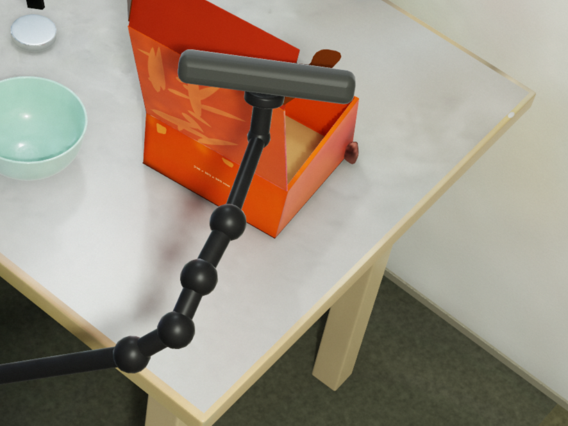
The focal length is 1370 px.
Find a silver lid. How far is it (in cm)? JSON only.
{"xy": [27, 34], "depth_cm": 192.4}
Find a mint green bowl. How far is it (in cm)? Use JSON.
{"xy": [38, 120], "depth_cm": 182.0}
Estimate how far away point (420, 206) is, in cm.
183.6
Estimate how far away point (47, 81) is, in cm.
179.2
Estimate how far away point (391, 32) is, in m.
2.047
